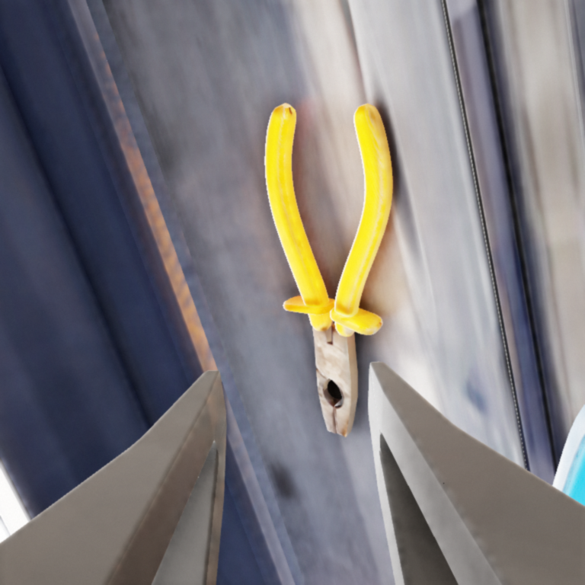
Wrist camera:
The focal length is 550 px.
Question: For pixel [331, 308] and pixel [63, 110], how much farther from the camera is the first? Tell me briefly.
Answer: My estimate is 9.6 cm.

Question: What's the camera's distance to the yellow pliers at pixel [279, 128]? Tell me briefly.
Answer: I'd estimate 20.7 cm.

Question: Pixel [344, 113] — depth? Tell me briefly.
Answer: It's about 20.6 cm away.

